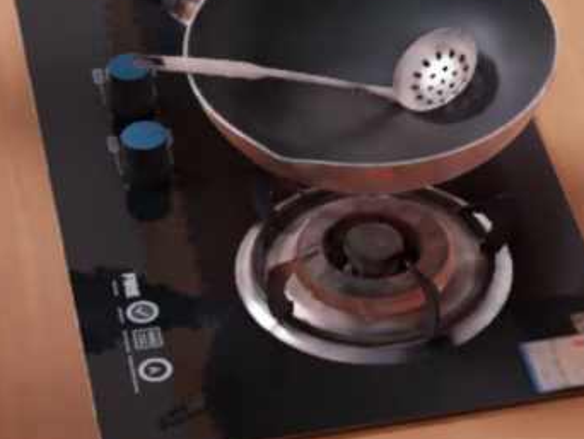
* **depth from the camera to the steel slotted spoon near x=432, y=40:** 208 cm.
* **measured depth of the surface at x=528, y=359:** 199 cm.
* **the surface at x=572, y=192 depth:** 215 cm.
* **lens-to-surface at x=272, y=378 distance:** 198 cm.
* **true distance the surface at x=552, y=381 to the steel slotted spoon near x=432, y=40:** 30 cm.
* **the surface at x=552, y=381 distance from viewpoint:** 197 cm.
